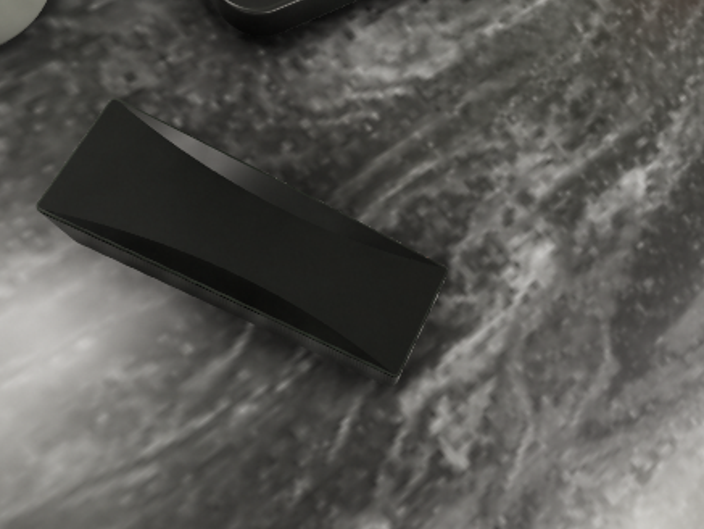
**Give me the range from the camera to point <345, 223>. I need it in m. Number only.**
0.178

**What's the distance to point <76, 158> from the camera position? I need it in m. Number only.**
0.185

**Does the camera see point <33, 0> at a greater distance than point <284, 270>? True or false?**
True

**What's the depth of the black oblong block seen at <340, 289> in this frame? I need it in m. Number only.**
0.171

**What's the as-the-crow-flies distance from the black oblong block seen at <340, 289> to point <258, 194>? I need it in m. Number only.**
0.040

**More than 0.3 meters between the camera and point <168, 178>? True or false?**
False

